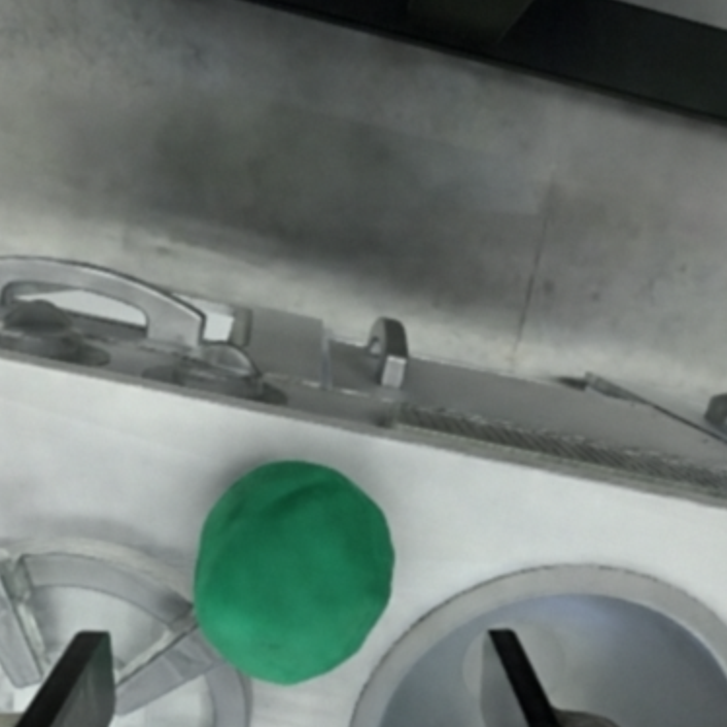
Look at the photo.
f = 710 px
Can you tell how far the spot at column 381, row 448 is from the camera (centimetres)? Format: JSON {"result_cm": 25}
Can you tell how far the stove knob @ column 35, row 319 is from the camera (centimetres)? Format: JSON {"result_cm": 28}
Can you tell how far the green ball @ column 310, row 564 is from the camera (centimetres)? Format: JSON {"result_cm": 19}
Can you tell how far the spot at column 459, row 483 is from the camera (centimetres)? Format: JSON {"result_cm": 25}
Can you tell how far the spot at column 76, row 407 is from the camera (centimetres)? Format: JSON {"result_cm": 24}
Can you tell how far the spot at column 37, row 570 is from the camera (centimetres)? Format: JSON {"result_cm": 23}
